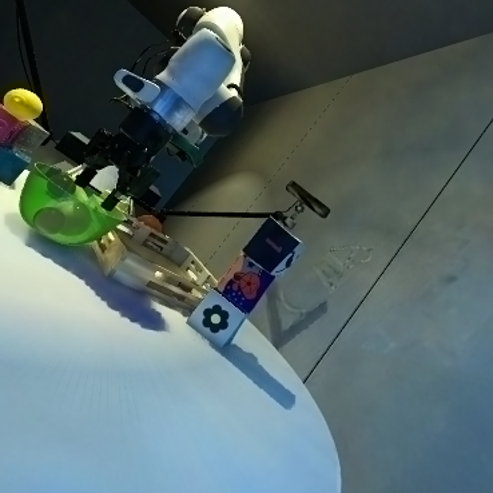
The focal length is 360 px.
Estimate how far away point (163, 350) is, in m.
0.49
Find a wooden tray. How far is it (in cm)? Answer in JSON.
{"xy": [136, 270], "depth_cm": 60.7}
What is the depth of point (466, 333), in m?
0.90
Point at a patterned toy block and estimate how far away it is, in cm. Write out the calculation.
Position in the image: (243, 275)
Endpoints: (231, 300), (258, 264)
Apparent size = sqrt((258 - 231)^2 + (300 - 264)^2) = 45 px
True size ≈ 7.8 cm
Distance = focal length * true size / apparent size = 360 * 7.8 / 45 = 62.4 cm
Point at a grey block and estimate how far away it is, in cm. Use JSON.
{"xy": [36, 138], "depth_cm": 73.0}
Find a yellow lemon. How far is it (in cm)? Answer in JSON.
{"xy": [22, 108], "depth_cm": 62.6}
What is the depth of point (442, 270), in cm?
106.1
